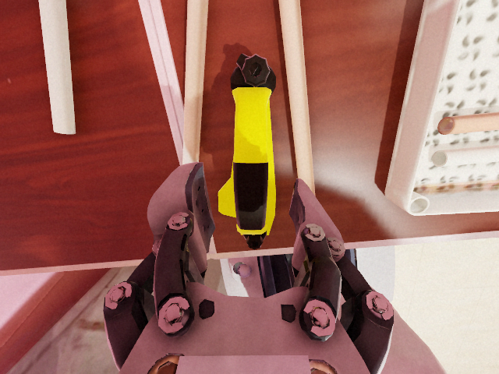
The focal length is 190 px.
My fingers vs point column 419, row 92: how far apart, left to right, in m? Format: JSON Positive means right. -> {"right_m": 0.135}
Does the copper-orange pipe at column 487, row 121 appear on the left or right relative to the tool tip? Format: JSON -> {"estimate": "right"}
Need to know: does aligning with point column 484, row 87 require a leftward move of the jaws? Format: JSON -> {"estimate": false}
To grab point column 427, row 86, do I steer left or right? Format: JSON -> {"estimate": "right"}
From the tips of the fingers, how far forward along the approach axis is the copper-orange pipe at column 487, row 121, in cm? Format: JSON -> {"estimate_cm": 5.9}
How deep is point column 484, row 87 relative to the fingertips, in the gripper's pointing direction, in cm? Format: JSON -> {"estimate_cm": 8.5}
